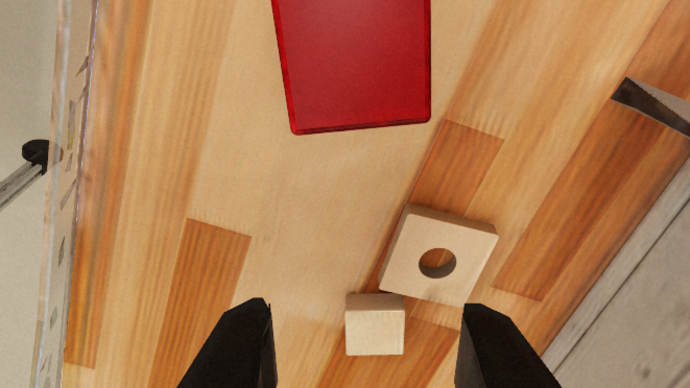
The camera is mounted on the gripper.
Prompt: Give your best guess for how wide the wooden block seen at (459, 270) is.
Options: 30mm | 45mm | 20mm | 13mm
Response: 45mm

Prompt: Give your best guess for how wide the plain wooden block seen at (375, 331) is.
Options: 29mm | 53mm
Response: 29mm

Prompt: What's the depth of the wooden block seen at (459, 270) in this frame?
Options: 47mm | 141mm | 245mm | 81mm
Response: 245mm

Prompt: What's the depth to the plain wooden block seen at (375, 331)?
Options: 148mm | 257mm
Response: 257mm

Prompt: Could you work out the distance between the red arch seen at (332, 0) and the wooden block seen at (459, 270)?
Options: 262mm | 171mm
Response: 171mm

